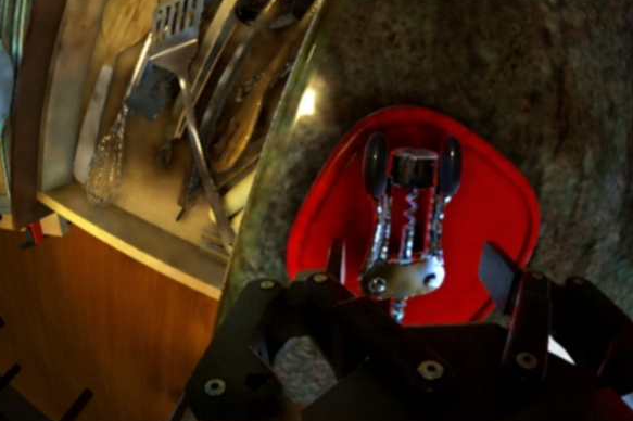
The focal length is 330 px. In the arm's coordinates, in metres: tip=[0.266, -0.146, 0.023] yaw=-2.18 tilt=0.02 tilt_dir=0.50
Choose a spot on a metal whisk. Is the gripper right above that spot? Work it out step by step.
Metal whisk: pixel (118, 119)
Going straight down, the gripper lands at: (407, 233)
Error right in the picture ~ -0.350 m
Error up in the picture ~ 0.077 m
Picture right, in the arm's axes = (cos(yaw), sin(yaw)) = (cos(-2.18), sin(-2.18)) = (-0.572, -0.820)
Picture up, in the arm's axes = (-sin(yaw), cos(yaw)) = (0.820, -0.572)
Move = error right * picture right + error up * picture up = -0.350 * (-0.572, -0.820) + 0.077 * (0.820, -0.572) = (0.263, 0.243) m
New position = tip + move = (0.266, -0.146) + (0.263, 0.243) = (0.529, 0.097) m
Length of the move = sqrt(0.263**2 + 0.243**2) = 0.358 m
Lined up (within 0.02 m)? 0.358 >= 0.02, so no
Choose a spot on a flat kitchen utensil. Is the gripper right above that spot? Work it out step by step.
Flat kitchen utensil: pixel (149, 111)
Going straight down, the gripper lands at: (407, 233)
Error right in the picture ~ -0.271 m
Error up in the picture ~ 0.081 m
Picture right, in the arm's axes = (cos(yaw), sin(yaw)) = (cos(-2.18), sin(-2.18)) = (-0.572, -0.820)
Picture up, in the arm's axes = (-sin(yaw), cos(yaw)) = (0.820, -0.572)
Move = error right * picture right + error up * picture up = -0.271 * (-0.572, -0.820) + 0.081 * (0.820, -0.572) = (0.221, 0.176) m
New position = tip + move = (0.266, -0.146) + (0.221, 0.176) = (0.487, 0.030) m
Length of the move = sqrt(0.221**2 + 0.176**2) = 0.283 m
Lined up (within 0.02 m)? 0.283 >= 0.02, so no
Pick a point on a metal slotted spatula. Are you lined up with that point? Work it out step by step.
Metal slotted spatula: pixel (163, 54)
Going straight down, the gripper lands at: (407, 233)
Error right in the picture ~ -0.247 m
Error up in the picture ~ 0.143 m
Picture right, in the arm's axes = (cos(yaw), sin(yaw)) = (cos(-2.18), sin(-2.18)) = (-0.572, -0.820)
Picture up, in the arm's axes = (-sin(yaw), cos(yaw)) = (0.820, -0.572)
Move = error right * picture right + error up * picture up = -0.247 * (-0.572, -0.820) + 0.143 * (0.820, -0.572) = (0.259, 0.121) m
New position = tip + move = (0.266, -0.146) + (0.259, 0.121) = (0.525, -0.025) m
Length of the move = sqrt(0.259**2 + 0.121**2) = 0.286 m
Lined up (within 0.02 m)? 0.286 >= 0.02, so no
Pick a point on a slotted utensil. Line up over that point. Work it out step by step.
Slotted utensil: pixel (218, 22)
Going straight down, the gripper lands at: (407, 233)
Error right in the picture ~ -0.185 m
Error up in the picture ~ 0.174 m
Picture right, in the arm's axes = (cos(yaw), sin(yaw)) = (cos(-2.18), sin(-2.18)) = (-0.572, -0.820)
Picture up, in the arm's axes = (-sin(yaw), cos(yaw)) = (0.820, -0.572)
Move = error right * picture right + error up * picture up = -0.185 * (-0.572, -0.820) + 0.174 * (0.820, -0.572) = (0.248, 0.052) m
New position = tip + move = (0.266, -0.146) + (0.248, 0.052) = (0.514, -0.094) m
Length of the move = sqrt(0.248**2 + 0.052**2) = 0.253 m
Lined up before the move (within 0.02 m)? 0.253 >= 0.02, so no
